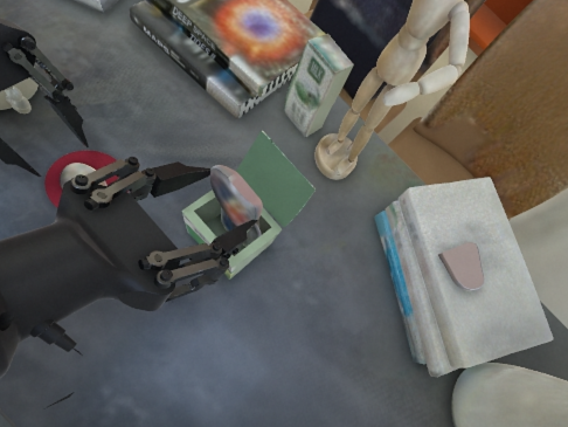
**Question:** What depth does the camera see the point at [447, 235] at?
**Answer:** The depth is 400 millimeters.

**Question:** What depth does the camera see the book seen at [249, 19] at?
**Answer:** The depth is 511 millimeters.

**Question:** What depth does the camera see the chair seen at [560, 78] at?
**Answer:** The depth is 721 millimeters.

